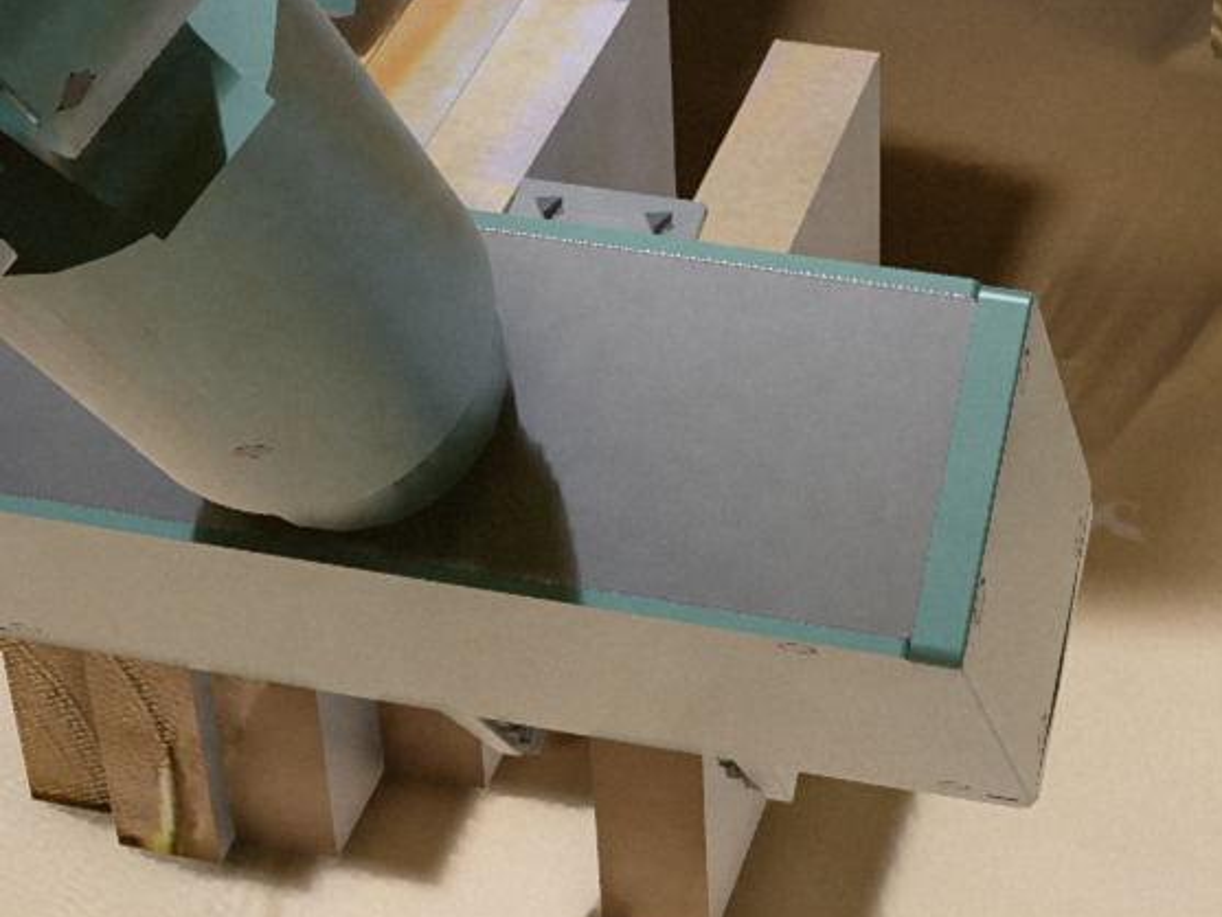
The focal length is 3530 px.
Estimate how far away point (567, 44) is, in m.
0.623
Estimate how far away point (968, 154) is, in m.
0.786
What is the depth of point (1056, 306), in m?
0.741
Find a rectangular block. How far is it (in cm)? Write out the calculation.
Position in the image: (156, 810)
Edge pixels: (103, 764), (219, 745)
Size in the image = √((219 - 103)² + (764 - 745)²) = 118 px
Actual size ≈ 2.1 cm
Depth = focal length × actual size / size in the image = 3530 × 2.1 / 118 = 62.8 cm
